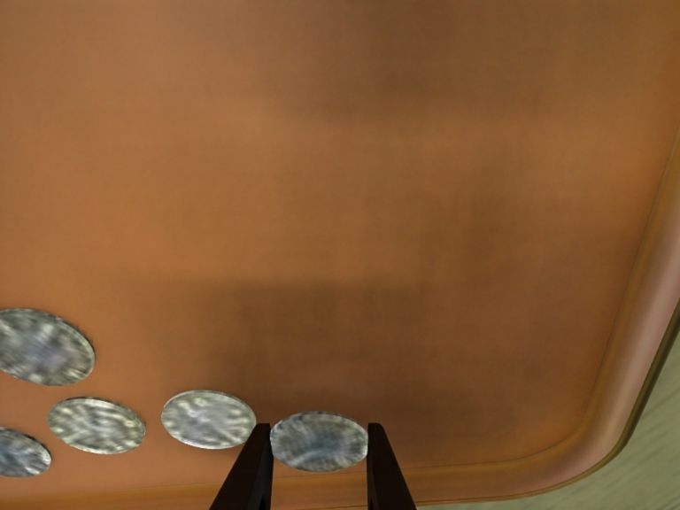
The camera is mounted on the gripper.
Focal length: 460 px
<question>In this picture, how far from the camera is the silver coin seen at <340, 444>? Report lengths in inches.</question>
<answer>4.5 in</answer>
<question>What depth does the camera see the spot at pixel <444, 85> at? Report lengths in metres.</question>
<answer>0.074 m</answer>
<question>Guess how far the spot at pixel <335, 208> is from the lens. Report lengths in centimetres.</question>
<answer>8.7 cm</answer>
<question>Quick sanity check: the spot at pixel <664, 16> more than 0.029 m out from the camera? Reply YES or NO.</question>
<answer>YES</answer>
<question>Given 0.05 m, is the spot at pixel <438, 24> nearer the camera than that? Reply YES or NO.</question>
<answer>NO</answer>
